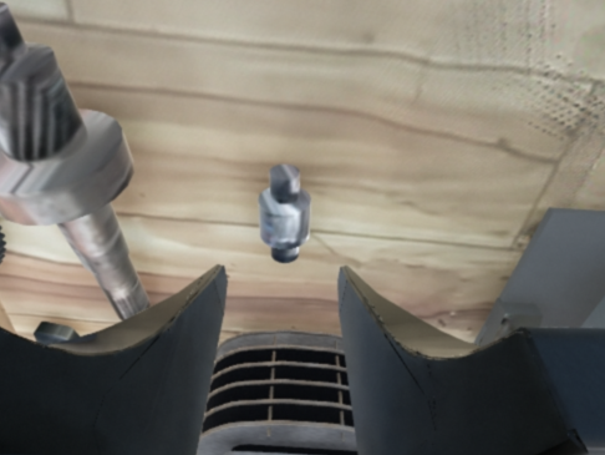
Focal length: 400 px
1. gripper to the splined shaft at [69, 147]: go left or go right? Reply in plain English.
It's left for the splined shaft at [69, 147].
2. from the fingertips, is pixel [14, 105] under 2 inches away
no
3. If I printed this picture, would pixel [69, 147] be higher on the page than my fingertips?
Yes.
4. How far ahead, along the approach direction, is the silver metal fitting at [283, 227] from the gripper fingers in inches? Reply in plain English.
0.7 inches ahead.
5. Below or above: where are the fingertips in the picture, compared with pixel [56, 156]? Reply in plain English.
In the picture, the fingertips are below pixel [56, 156].
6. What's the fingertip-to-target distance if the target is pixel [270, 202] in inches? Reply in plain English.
1.1 inches.
